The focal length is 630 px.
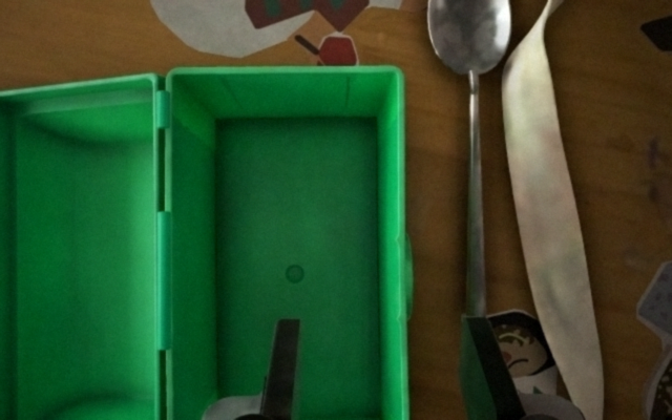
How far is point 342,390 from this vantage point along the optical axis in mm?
256

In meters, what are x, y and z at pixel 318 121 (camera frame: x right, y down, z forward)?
(-0.007, -0.037, 0.259)

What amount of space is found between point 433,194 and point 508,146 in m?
0.036

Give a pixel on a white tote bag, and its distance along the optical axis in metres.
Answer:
(547,264), 0.256 metres

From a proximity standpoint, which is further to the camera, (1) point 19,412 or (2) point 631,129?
(2) point 631,129

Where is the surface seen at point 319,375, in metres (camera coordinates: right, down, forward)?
(-0.007, 0.068, 0.256)

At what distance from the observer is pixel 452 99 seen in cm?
26.4

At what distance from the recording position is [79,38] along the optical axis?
26.5 centimetres

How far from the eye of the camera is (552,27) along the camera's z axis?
0.869ft

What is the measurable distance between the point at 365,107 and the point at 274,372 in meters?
0.133

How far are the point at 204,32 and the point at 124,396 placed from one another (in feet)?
0.503

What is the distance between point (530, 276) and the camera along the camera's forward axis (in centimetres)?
25.7

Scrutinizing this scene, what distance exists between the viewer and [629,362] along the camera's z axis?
261 mm

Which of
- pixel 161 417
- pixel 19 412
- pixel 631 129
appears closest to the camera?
pixel 161 417

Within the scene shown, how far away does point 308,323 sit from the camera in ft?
0.842

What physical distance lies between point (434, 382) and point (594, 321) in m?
0.070

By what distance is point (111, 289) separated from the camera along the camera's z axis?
0.254 meters

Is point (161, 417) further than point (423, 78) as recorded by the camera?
No

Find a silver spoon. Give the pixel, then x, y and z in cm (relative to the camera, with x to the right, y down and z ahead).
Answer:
(481, 27), at (6.1, -7.6, 26.2)
